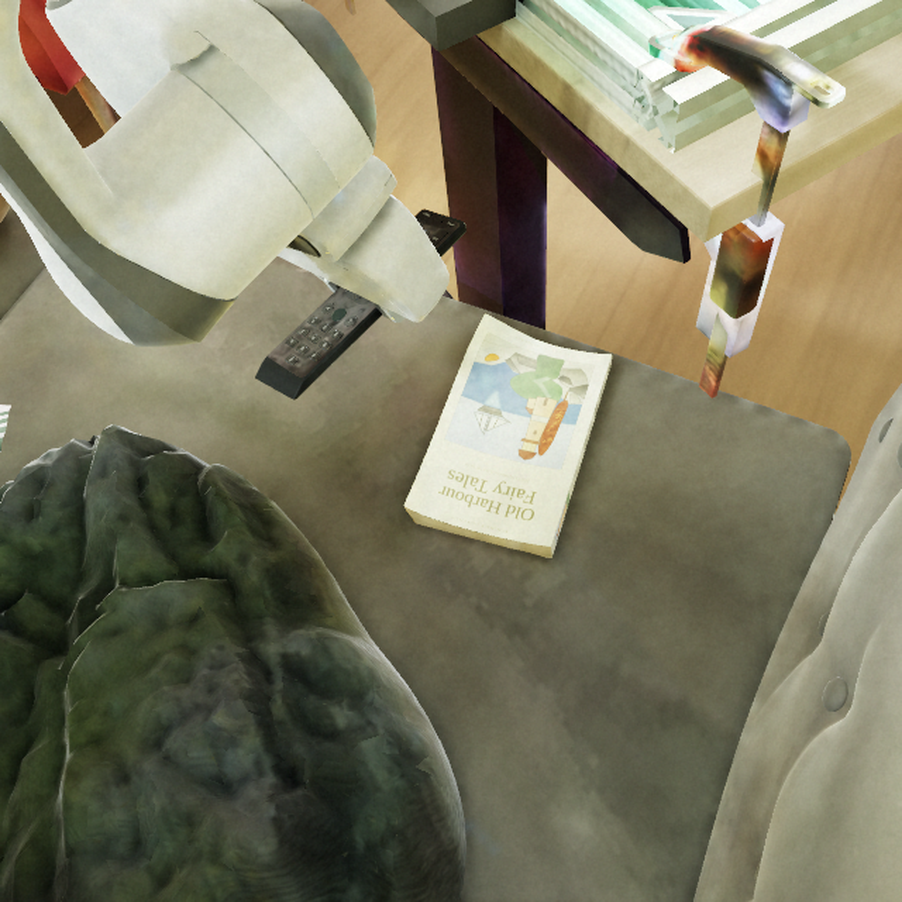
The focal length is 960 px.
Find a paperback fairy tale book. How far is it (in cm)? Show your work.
Location: (502, 461)
Edges: (441, 415), (581, 460)
Size in pixels = √((581 - 441)² + (460 - 415)²) = 147 px
Actual size ≈ 12.6 cm
Depth = focal length × actual size / size in pixels = 960 × 12.6 / 147 = 82.3 cm
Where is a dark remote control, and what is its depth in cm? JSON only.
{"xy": [317, 355], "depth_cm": 66.6}
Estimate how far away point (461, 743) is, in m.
0.70
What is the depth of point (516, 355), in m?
0.85
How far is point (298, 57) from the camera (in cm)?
43.5
